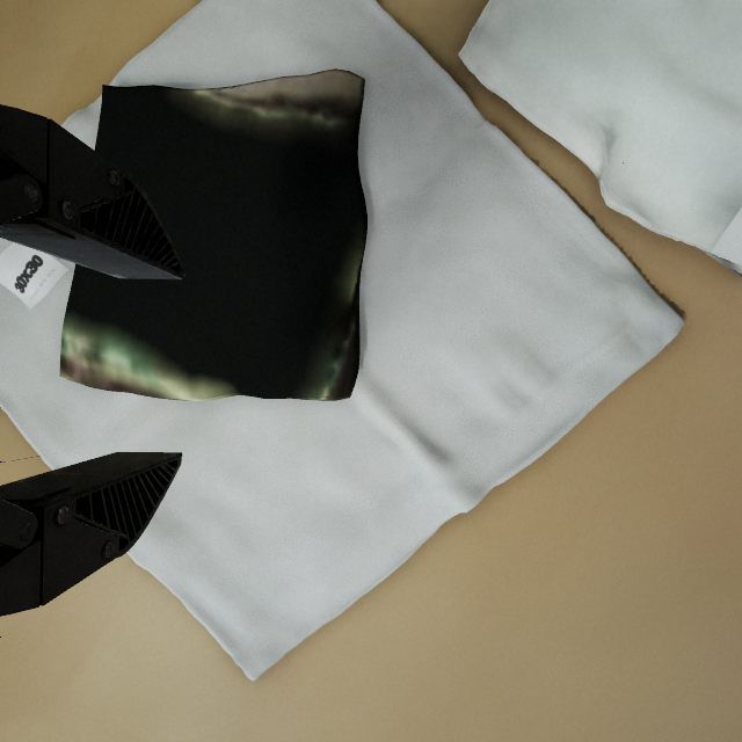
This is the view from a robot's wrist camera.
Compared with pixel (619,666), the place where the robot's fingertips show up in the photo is higher.
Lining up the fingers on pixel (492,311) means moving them 6 in to the right and 1 in up.
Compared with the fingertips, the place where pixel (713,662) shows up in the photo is lower.
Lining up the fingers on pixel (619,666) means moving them 8 in to the right and 6 in down.
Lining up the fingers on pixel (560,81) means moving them 7 in to the right and 6 in up.
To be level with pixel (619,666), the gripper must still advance 3 in.
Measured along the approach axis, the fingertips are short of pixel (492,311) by 3 in.
